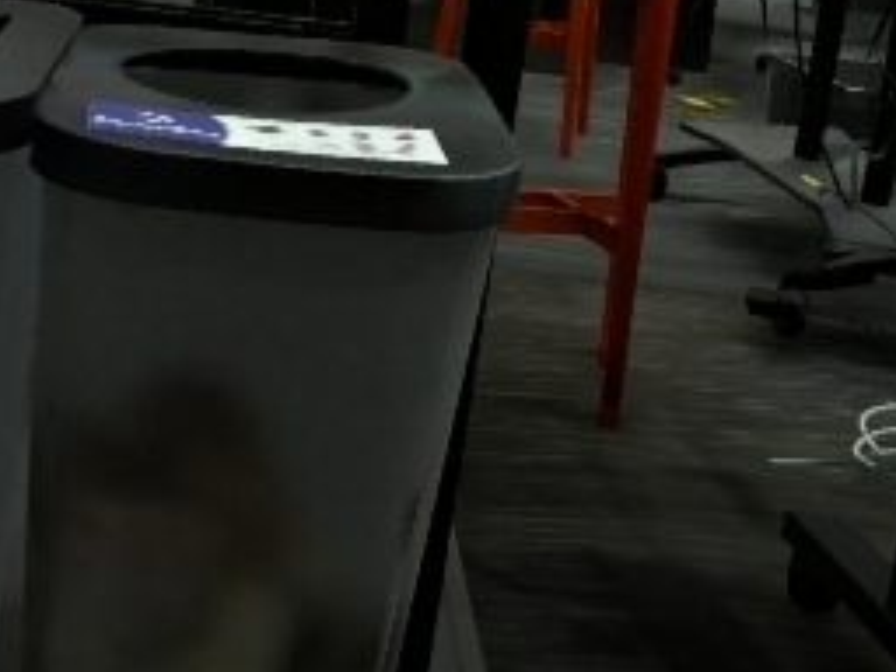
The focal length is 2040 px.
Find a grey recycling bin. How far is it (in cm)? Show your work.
Position in the image: (243, 467)
Endpoints: (28, 498), (426, 531)
Span in the image = √((426 − 28)² + (531 − 498)²) = 399 px
Real span ≈ 23.5 cm
Distance from the camera = focal length × real span ÷ span in the image = 2040 × 23.5 ÷ 399 = 120.2 cm
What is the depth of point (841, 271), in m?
2.758
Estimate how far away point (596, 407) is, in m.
2.536
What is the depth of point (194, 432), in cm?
116.3
